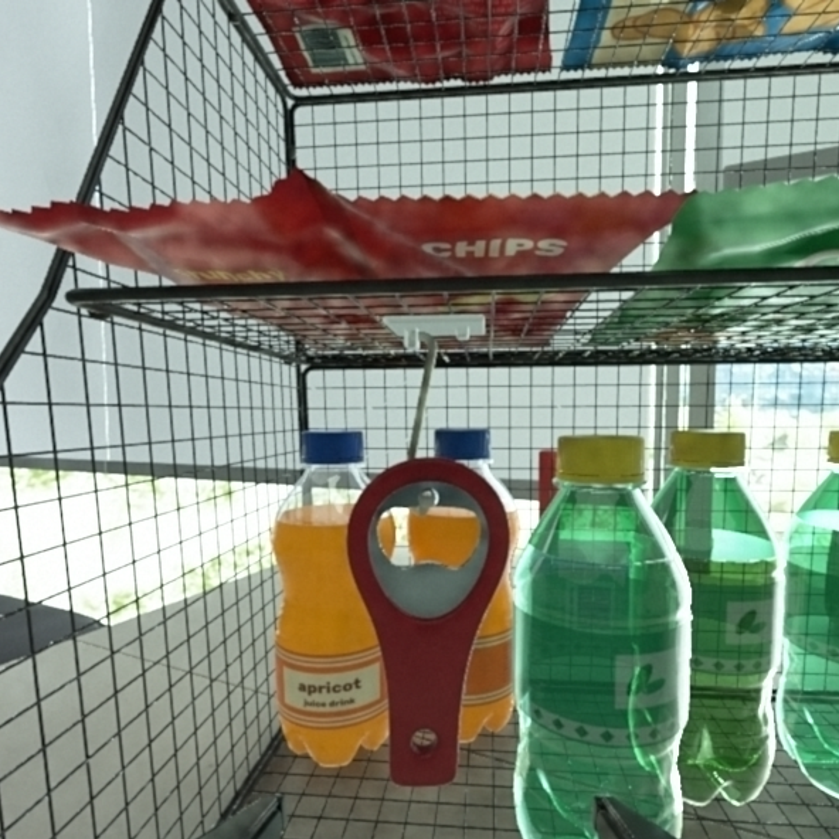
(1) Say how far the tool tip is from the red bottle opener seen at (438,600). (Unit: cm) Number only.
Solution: 6.2
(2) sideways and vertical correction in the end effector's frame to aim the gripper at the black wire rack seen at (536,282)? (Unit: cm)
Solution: 2.3 to the right / 9.6 up
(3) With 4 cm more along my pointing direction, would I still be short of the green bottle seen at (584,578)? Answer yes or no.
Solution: Yes
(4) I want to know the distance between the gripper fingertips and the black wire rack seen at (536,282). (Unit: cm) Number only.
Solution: 11.0
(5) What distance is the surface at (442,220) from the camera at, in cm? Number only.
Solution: 10.4
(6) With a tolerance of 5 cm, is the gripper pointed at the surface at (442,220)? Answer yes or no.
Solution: No
